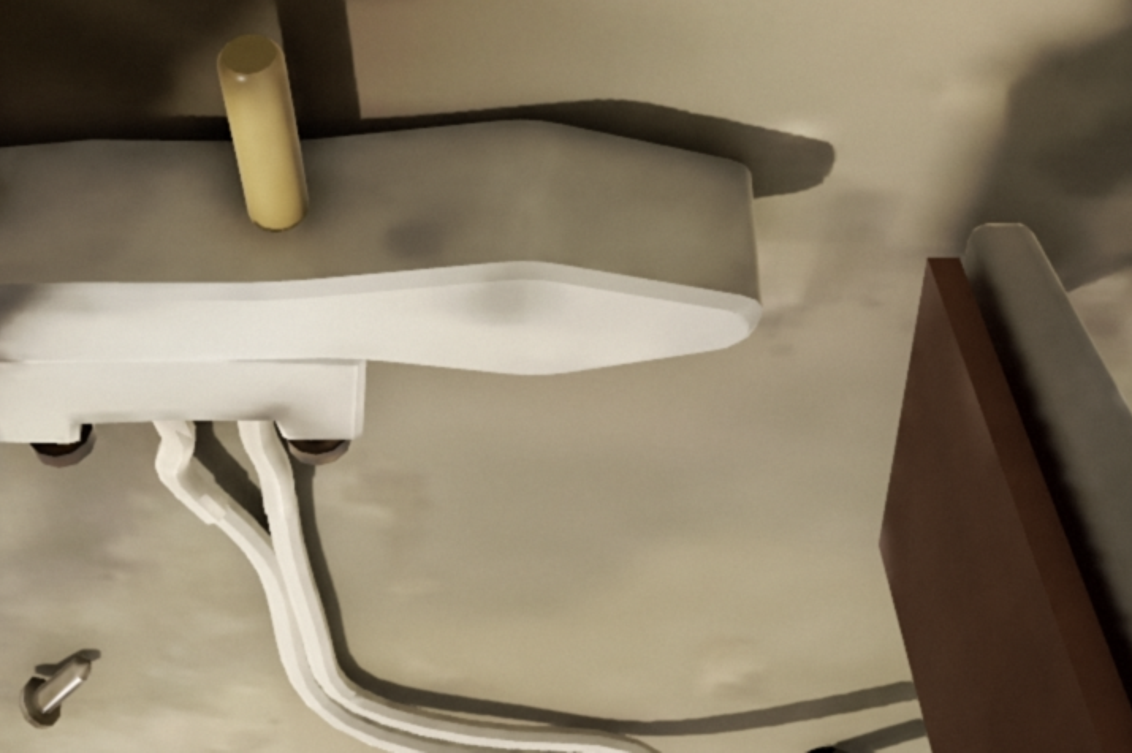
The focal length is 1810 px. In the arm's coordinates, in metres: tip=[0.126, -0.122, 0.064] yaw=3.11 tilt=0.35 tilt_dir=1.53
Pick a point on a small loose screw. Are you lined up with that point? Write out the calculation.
Small loose screw: pixel (38, 690)
Where the gripper would land: (321, 355)
Offset right in the picture ≈ -0.037 m
Offset up in the picture ≈ -0.082 m
Picture right, in the arm's axes = (cos(yaw), sin(yaw)) = (cos(3.11), sin(3.11)) = (-1.000, 0.032)
Picture up, in the arm's axes = (-sin(yaw), cos(yaw)) = (-0.032, -1.000)
Move = offset right × picture right + offset up × picture up = -0.037 × (-1.000, 0.032) + (-0.082) × (-0.032, -1.000) = (0.040, 0.081) m
Goal = tip + move = (0.126, -0.122) + (0.040, 0.081) = (0.166, -0.041) m
Distance to move = √(0.040² + 0.081²) = 0.090 m
Lined up (within 0.02 m)? 0.090 ≥ 0.02, so no
